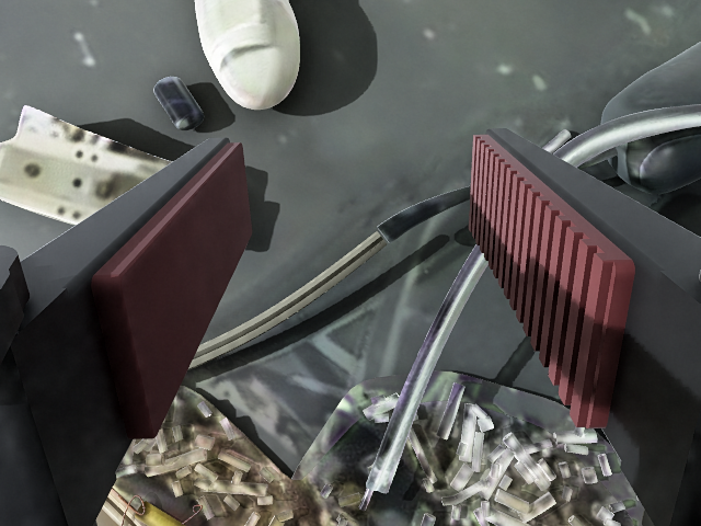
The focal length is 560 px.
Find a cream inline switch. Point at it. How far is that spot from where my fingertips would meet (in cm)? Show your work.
Where the fingertips would meet: pixel (358, 185), depth: about 12.5 cm
Cream inline switch: pixel (246, 46), depth: about 19.9 cm
Ahead = object depth - fingertip depth = 19.9 - 12.5 = 7.4 cm
Right of the fingertips: about -3.9 cm
Down from the fingertips: about -5.9 cm
Distance = sqrt(ahead^2 + right^2 + down^2) = sqrt(7.4^2 + (-3.9)^2 + (-5.9)^2) = 10.2 cm
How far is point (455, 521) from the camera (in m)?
0.19
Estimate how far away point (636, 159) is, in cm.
18.3
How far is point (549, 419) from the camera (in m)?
0.20
